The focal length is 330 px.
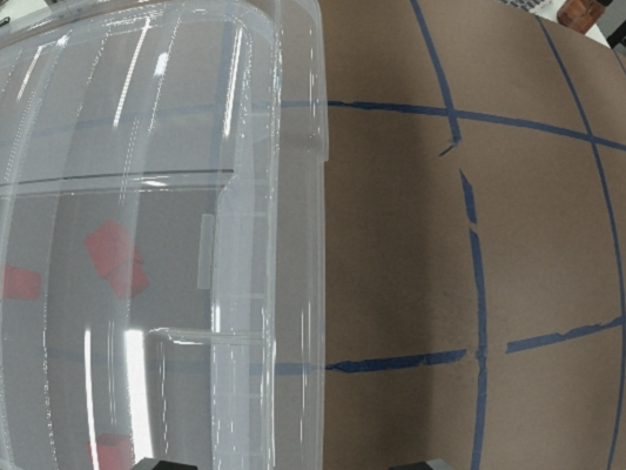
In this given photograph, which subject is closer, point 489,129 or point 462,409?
point 462,409

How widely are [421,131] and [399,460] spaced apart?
1.007ft

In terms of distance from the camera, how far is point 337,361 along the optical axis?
0.839ft

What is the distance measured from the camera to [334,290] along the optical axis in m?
0.27

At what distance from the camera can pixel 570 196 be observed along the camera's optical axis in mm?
308

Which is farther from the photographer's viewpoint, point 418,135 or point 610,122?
point 610,122

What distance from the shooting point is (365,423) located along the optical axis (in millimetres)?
245

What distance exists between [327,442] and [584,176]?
416mm

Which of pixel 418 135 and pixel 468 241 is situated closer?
pixel 468 241

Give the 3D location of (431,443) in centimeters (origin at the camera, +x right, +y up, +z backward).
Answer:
(10.9, -18.4, -24.4)

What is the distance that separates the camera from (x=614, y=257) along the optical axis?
0.977 ft

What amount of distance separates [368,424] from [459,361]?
0.10 m

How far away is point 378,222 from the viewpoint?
0.930 feet

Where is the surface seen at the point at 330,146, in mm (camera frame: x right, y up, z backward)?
(16, 81, -296)

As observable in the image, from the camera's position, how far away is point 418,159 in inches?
11.82

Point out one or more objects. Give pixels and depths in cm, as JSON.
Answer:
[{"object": "amber flask", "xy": [573, 14], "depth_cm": 44.7}]

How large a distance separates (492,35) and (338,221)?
354 millimetres

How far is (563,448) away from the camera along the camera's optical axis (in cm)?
24.5
